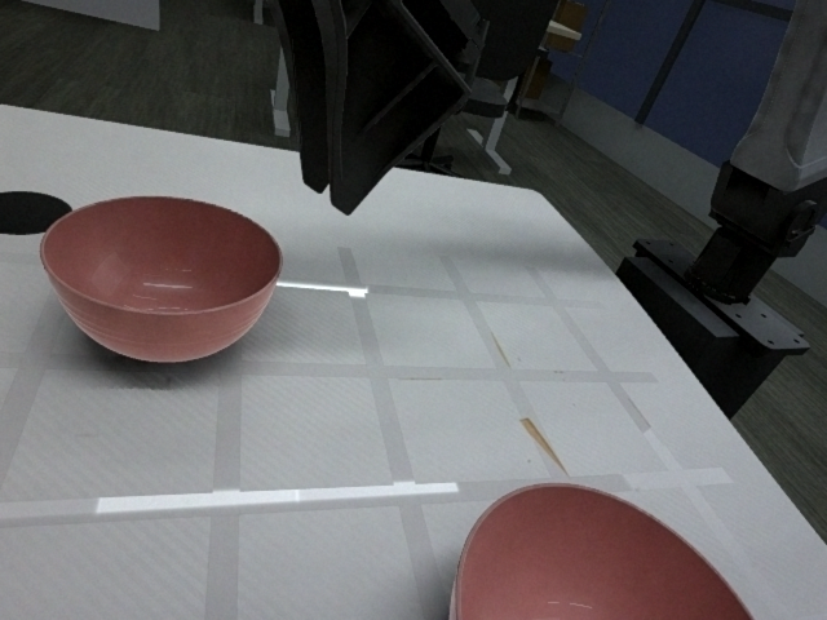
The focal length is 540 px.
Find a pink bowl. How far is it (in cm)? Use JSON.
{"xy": [203, 286], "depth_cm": 34.3}
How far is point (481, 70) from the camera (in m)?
1.994
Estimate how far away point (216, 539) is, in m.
0.228
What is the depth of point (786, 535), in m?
0.318
